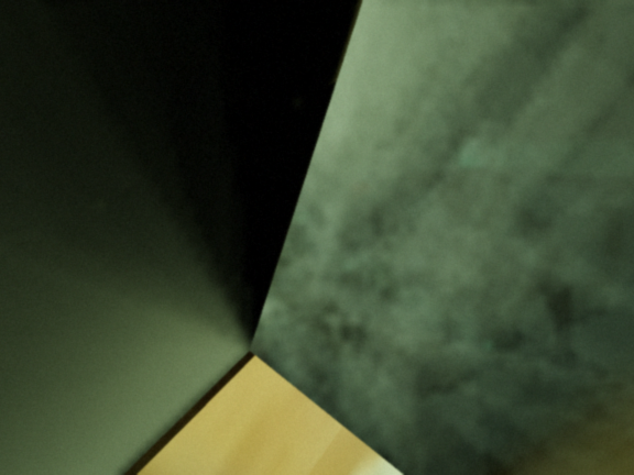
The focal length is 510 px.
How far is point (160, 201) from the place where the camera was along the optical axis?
1.17m

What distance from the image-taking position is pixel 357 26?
4.753 feet

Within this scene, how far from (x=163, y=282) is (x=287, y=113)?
0.58m

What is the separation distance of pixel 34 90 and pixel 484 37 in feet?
3.34

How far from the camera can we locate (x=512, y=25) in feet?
3.99

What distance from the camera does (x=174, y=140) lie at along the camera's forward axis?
1.07 metres

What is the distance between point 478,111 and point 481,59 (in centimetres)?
13.6

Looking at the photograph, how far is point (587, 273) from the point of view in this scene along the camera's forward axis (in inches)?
55.84

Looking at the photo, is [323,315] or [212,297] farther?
[323,315]

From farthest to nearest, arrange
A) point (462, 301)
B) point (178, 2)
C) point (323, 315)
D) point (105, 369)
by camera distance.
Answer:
point (323, 315)
point (462, 301)
point (105, 369)
point (178, 2)

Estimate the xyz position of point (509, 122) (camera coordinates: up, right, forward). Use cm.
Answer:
(30.3, 50.7, 133.6)

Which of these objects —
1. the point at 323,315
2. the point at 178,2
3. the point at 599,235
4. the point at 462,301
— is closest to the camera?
the point at 178,2

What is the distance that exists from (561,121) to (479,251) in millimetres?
477

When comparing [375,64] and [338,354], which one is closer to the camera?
[375,64]

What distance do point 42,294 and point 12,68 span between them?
1.601 feet

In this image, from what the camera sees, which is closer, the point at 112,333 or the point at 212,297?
the point at 112,333

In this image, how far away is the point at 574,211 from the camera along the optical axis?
135.4 cm

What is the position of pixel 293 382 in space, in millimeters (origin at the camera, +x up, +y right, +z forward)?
(-737, -119, 2610)

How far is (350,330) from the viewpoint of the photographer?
214.2 centimetres

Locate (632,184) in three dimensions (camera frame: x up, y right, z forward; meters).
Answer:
(0.131, 0.776, 1.237)

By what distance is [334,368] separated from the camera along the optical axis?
2348 millimetres

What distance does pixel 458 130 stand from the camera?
56.21 inches

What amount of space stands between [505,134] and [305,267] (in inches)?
39.88
